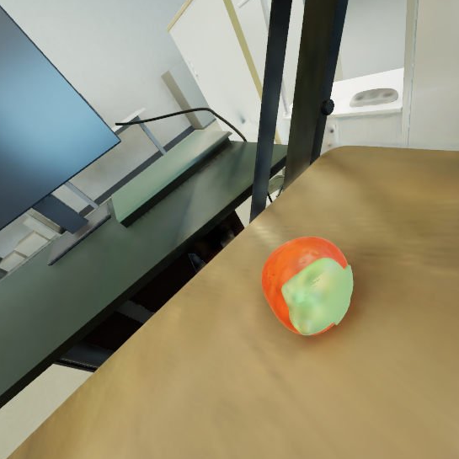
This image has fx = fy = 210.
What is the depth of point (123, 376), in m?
0.126
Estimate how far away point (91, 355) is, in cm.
37.9
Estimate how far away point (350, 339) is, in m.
0.086
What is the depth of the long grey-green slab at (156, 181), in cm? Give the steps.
True span ≈ 35.6 cm
Opposite edges: (115, 214), (219, 131)
Apparent span = √((219 − 115)² + (214 − 131)²) = 133 px
Distance from the camera = focal length × true span / apparent span = 210 × 35.6 / 133 = 56.2 cm
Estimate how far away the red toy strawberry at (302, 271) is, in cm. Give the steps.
True span ≈ 3.5 cm
Opposite edges: (286, 242), (331, 326)
Apparent span = √((331 − 286)² + (326 − 242)²) = 95 px
Distance from the camera = focal length × true span / apparent span = 210 × 3.5 / 95 = 7.7 cm
